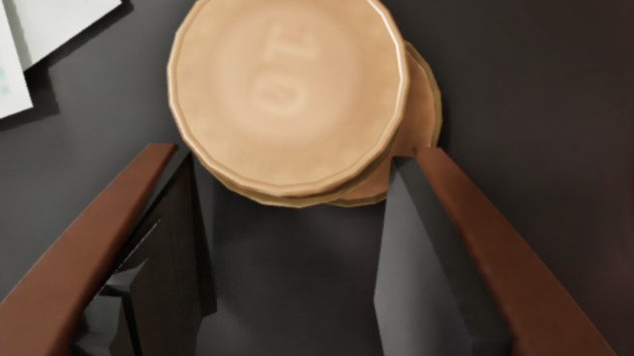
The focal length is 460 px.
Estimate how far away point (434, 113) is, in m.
0.06
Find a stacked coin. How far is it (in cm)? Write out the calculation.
Position in the image: (311, 87)
Edge pixels: (177, 125), (399, 30)
Span in pixels = √((399 - 177)² + (125 - 30)²) = 241 px
True span ≈ 2.6 cm
Depth = focal length × true span / span in pixels = 460 × 2.6 / 241 = 5.0 cm
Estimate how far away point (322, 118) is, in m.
0.05
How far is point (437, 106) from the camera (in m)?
0.06
